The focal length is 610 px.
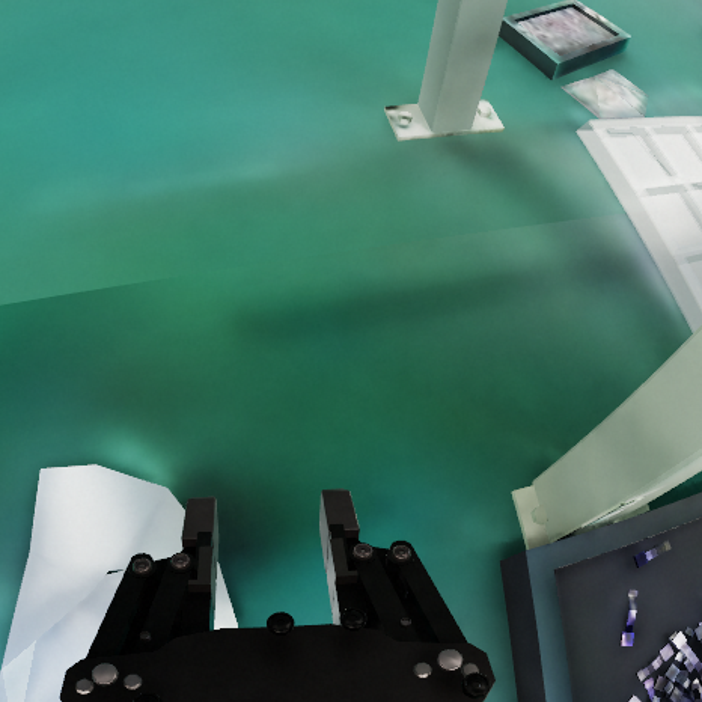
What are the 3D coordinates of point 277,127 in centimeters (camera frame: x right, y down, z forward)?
(-5.2, -17.0, 44.4)

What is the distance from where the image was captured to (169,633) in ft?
0.414

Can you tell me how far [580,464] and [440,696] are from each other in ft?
0.639

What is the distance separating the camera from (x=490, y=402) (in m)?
0.359

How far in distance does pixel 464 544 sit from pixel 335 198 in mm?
242

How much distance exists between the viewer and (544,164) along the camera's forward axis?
0.453 metres

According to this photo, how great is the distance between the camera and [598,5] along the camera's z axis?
589 millimetres

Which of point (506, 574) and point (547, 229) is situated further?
point (547, 229)

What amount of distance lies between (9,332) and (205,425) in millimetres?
144

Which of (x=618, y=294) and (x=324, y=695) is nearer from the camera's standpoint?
(x=324, y=695)

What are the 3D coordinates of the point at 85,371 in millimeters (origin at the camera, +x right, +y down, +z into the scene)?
(-157, 14, 340)

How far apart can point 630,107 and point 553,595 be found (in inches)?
16.92

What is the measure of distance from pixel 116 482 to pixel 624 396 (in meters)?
0.308

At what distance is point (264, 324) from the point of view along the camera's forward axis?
14.44 inches

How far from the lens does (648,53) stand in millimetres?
554

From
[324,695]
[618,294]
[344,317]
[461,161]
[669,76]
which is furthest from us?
[669,76]

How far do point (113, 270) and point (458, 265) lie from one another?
8.91 inches

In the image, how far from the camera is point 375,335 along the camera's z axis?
14.61 inches

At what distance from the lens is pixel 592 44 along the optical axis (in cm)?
51.2

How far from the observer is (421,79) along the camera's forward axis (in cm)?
48.7

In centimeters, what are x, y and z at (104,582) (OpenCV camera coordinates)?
(-12.2, 12.2, 28.3)

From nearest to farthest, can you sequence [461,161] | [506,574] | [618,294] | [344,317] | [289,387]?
1. [506,574]
2. [289,387]
3. [344,317]
4. [618,294]
5. [461,161]

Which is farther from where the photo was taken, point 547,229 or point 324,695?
point 547,229
